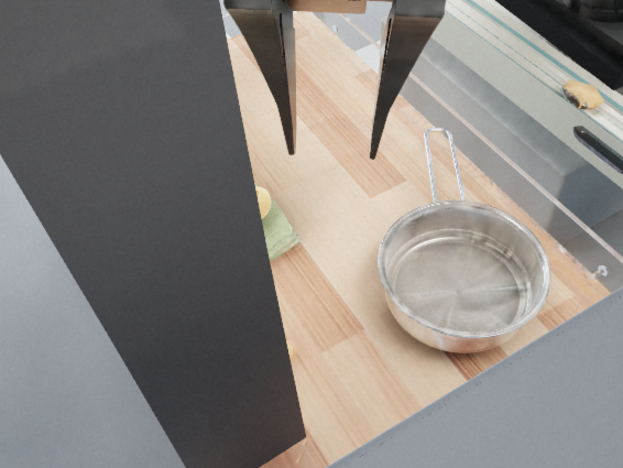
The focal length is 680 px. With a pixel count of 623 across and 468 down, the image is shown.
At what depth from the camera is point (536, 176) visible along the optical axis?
0.754 meters

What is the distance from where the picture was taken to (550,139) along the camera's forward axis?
744mm

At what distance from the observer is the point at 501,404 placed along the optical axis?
13.5 cm

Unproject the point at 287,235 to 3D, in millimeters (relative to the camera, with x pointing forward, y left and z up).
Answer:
(444, 15, -1)

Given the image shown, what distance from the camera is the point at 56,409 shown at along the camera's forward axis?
0.951 meters

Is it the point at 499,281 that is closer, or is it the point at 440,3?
the point at 440,3

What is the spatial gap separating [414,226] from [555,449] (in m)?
0.300

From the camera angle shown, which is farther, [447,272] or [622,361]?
[447,272]

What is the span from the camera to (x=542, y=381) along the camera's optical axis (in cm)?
13.8

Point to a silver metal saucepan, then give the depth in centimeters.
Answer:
(430,259), 43.1 centimeters

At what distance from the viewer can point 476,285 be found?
0.418 m

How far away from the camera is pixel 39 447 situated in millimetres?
918

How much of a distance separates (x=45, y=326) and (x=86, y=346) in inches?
3.13

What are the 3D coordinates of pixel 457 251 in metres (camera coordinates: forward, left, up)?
(0.434, -0.094, -0.011)

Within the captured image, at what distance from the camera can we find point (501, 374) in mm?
139

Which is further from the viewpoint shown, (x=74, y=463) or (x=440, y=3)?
(x=74, y=463)
